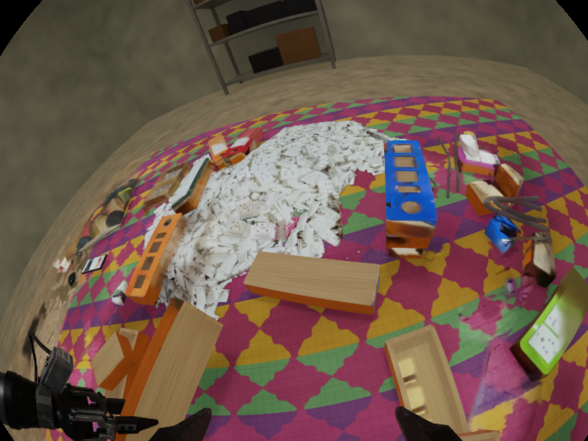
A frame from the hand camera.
lateral correction for the long wooden block @ (x=359, y=297) ... 92 mm right
lateral move to align with the lime green box @ (x=541, y=350) ... 356 mm right
the spot at pixel (x=361, y=309) left-right offset from the fingertips ... 98 mm right
the spot at pixel (x=264, y=225) left or right of hand ... left
the lime green box @ (x=541, y=350) forward offset from fingertips along the gripper's pointing direction ... 89 mm
